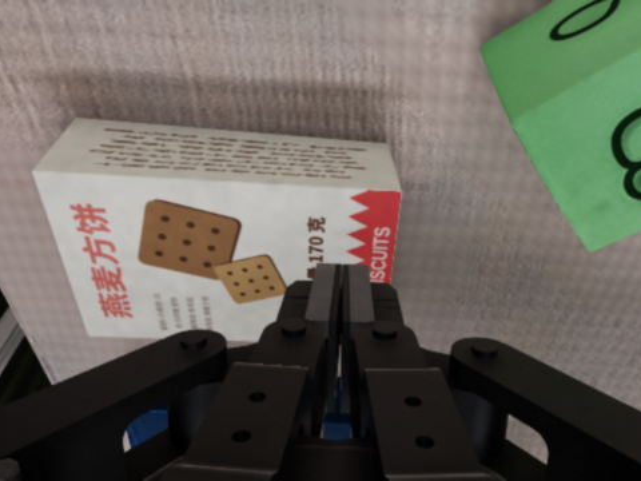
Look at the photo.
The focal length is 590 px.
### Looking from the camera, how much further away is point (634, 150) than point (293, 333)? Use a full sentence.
Point (634, 150) is more remote from the camera than point (293, 333) by 0.081 meters.

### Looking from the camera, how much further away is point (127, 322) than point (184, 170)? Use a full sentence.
Point (127, 322) is more remote from the camera than point (184, 170) by 0.049 meters.

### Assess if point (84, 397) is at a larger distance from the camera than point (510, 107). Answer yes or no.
no

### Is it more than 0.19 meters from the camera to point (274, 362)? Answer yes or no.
no

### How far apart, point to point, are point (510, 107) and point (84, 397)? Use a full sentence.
distance from point (510, 107) to point (84, 397) is roughly 0.158 meters

